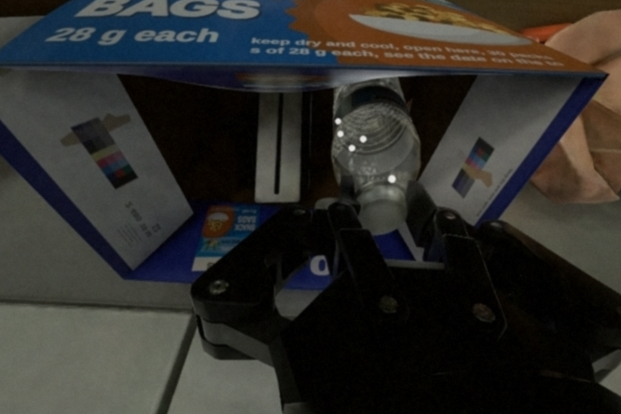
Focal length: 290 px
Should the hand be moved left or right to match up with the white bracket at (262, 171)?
From the hand's current position, the white bracket at (262, 171) is to the left.
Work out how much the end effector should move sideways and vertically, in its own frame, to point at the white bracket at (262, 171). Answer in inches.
To line the gripper up with the white bracket at (262, 171) in its own frame, it should move 3.7in to the left and 1.1in down.
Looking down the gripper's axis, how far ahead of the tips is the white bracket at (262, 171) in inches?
The forward offset of the white bracket at (262, 171) from the gripper's fingertips along the approach axis is 3.8in.
